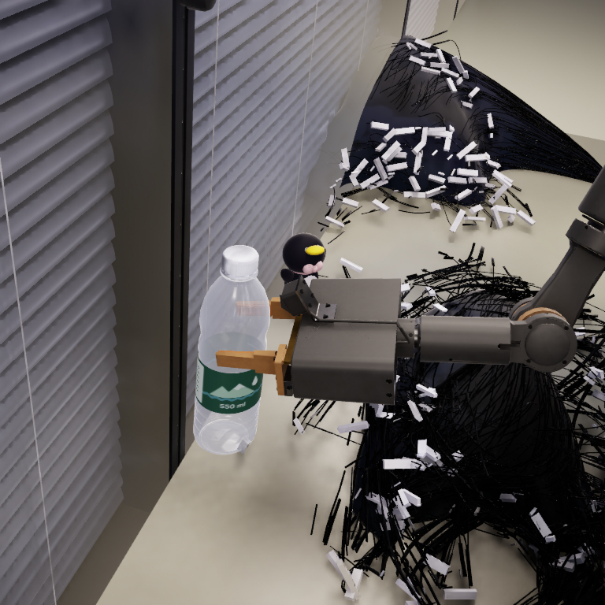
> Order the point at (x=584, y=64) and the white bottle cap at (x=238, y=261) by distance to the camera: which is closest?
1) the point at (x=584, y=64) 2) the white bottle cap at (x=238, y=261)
2
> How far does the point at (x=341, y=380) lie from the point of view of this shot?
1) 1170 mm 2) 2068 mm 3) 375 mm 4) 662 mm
4
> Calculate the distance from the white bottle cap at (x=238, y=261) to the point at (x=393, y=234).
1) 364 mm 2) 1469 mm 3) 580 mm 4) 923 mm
3
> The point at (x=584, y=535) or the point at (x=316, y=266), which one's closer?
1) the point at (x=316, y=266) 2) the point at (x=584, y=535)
2
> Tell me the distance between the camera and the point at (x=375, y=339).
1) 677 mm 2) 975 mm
1
